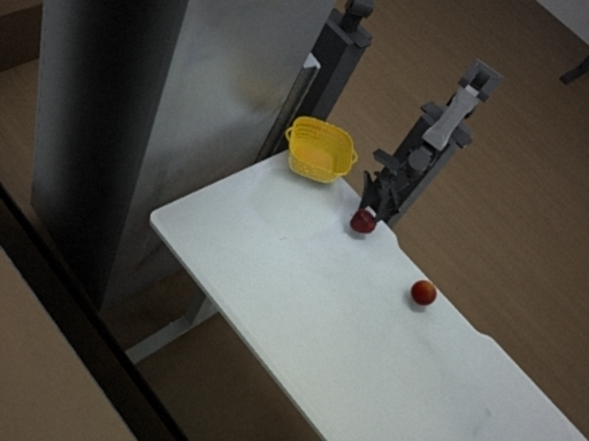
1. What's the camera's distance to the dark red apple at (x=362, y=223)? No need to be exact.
~6 ft.
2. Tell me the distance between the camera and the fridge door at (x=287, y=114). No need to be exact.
~6 ft.
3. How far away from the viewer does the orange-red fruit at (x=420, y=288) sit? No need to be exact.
~5 ft.
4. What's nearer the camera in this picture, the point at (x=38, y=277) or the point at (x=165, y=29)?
The point at (x=165, y=29).
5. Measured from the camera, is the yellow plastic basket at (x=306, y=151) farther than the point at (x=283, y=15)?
Yes.
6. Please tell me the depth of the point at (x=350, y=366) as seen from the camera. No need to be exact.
~5 ft.
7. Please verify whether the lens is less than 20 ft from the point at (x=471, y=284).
Yes.
